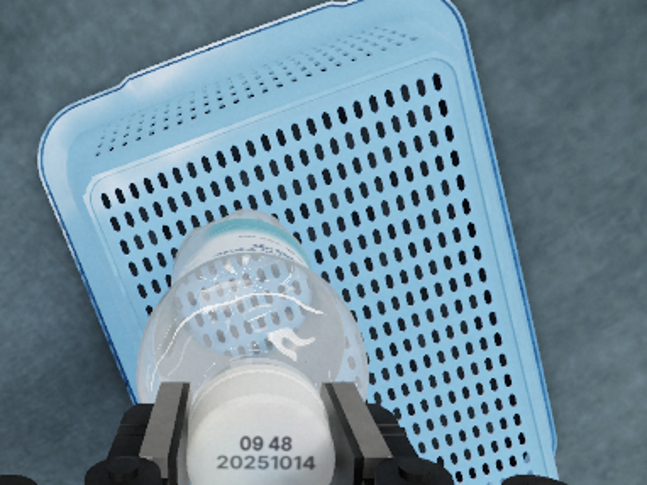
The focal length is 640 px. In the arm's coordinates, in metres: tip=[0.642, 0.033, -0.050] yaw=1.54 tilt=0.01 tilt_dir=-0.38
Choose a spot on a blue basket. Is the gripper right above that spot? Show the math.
Blue basket: at (431, 16)
Spot straight below the gripper: (254, 401)
Gap right in the image ≈ 0.110 m
Gap up in the image ≈ 0.123 m
Image right, in the arm's axes = (cos(yaw), sin(yaw)) = (cos(1.54), sin(1.54)) = (0.031, 1.000)
Image up, in the arm's axes = (-sin(yaw), cos(yaw)) = (-1.000, 0.031)
Move = gap right · image right + gap up · image up = 0.110 · (0.031, 1.000) + 0.123 · (-1.000, 0.031) = (-0.120, 0.114) m
Goal = tip + move = (0.642, 0.033) + (-0.120, 0.114) = (0.522, 0.147) m
Length of the move = √((-0.120)² + 0.114²) = 0.166 m
Lined up (within 0.02 m)? 0.166 ≥ 0.02, so no
